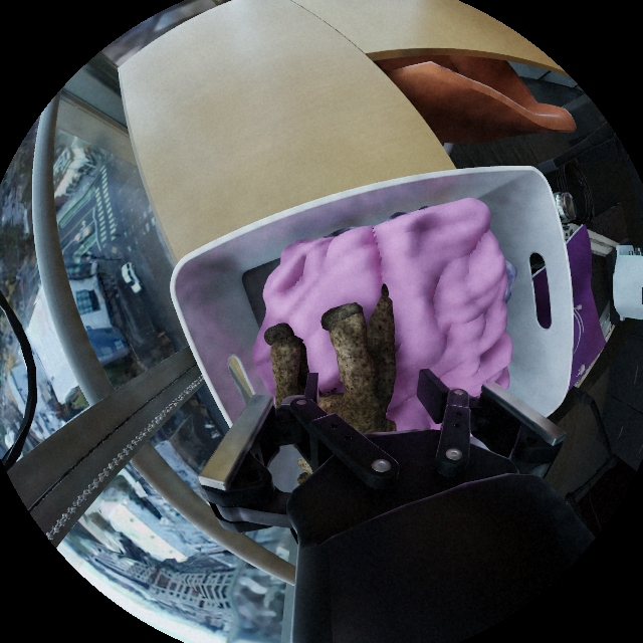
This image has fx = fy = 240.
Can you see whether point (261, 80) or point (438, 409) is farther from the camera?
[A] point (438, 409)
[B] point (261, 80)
B
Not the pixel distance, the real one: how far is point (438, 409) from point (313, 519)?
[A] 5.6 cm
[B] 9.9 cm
B
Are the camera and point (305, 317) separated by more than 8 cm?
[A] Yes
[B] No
A
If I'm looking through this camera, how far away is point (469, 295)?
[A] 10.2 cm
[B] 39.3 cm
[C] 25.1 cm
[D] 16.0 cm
D
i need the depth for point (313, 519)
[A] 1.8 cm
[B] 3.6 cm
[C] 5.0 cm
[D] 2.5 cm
C
